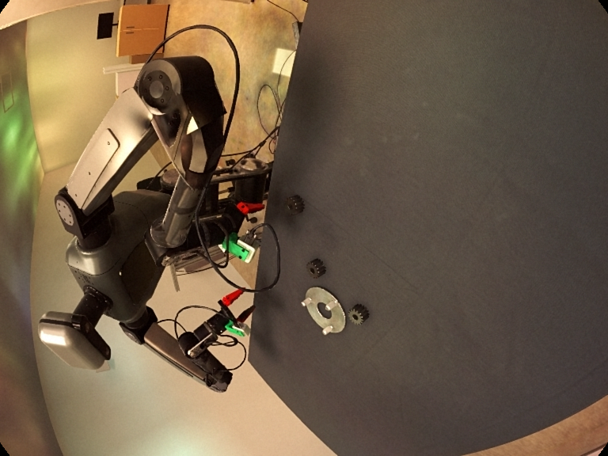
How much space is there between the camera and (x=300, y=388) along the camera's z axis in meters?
0.957

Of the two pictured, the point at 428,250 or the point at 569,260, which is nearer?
the point at 569,260

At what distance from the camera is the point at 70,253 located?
41.3 cm

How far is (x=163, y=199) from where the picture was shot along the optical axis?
672 mm

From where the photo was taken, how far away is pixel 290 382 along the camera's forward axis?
1017 millimetres

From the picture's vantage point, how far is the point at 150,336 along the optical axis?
0.669 metres

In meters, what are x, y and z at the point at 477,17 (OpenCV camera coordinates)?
(0.230, -0.279, 0.200)

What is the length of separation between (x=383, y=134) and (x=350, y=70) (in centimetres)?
13.0

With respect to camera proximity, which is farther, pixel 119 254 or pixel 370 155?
pixel 119 254

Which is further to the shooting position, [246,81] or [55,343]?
[246,81]

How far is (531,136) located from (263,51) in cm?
206.7

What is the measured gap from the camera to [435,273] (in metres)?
0.386

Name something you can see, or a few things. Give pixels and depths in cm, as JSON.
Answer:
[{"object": "silver gear", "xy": [358, 311], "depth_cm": 51.8}, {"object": "silver carrier plate", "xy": [337, 309], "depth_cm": 59.1}]

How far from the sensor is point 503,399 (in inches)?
12.48

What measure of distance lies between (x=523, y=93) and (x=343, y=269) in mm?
466

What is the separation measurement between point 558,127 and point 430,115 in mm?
187

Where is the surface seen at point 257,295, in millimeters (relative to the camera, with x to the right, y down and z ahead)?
(-172, 251, 919)

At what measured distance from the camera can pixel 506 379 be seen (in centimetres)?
31.1
